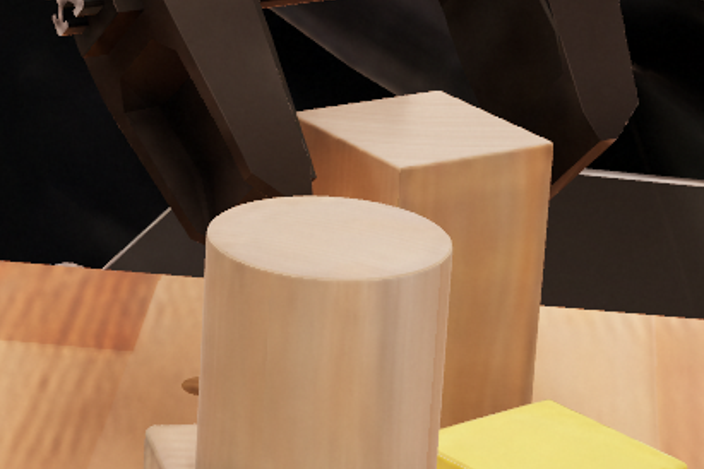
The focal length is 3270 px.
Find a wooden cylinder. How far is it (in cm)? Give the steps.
Pixel: (310, 351)
Edges: (200, 355), (443, 367)
Size in the image = sqrt((443 - 200)^2 + (367 - 355)^2) = 243 px
Real size: about 2.8 cm
Distance = focal length * real size / size in the image = 3270 * 2.8 / 243 = 37.7 cm
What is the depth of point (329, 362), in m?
0.362
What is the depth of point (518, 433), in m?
0.468
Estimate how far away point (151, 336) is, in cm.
58.1
